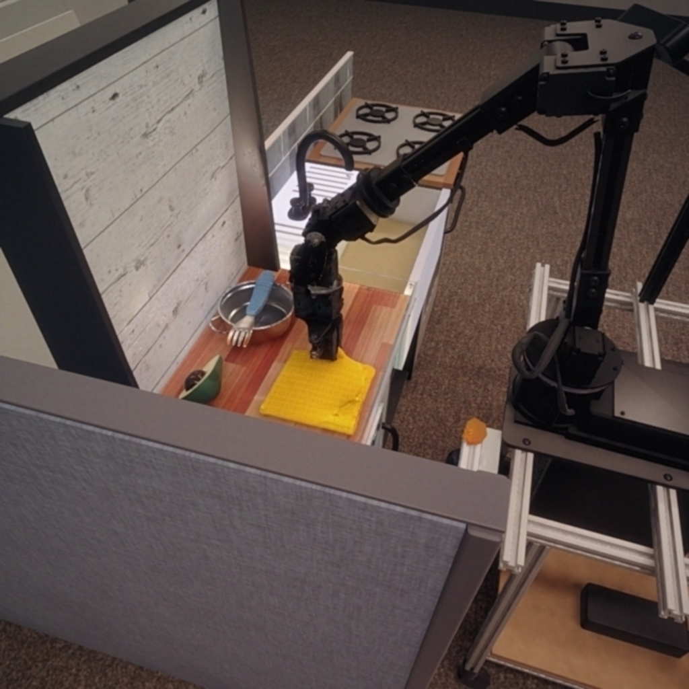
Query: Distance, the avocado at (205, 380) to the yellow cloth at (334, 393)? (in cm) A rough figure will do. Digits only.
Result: 15
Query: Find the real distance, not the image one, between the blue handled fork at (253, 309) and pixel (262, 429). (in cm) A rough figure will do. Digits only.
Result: 41
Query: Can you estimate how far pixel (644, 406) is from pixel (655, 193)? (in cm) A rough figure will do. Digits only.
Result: 179
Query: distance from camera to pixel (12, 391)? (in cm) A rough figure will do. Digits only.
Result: 35
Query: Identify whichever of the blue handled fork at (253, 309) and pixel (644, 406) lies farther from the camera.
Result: blue handled fork at (253, 309)
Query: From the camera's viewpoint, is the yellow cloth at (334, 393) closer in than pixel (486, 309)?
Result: yes
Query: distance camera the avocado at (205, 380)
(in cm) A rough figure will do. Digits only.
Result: 62
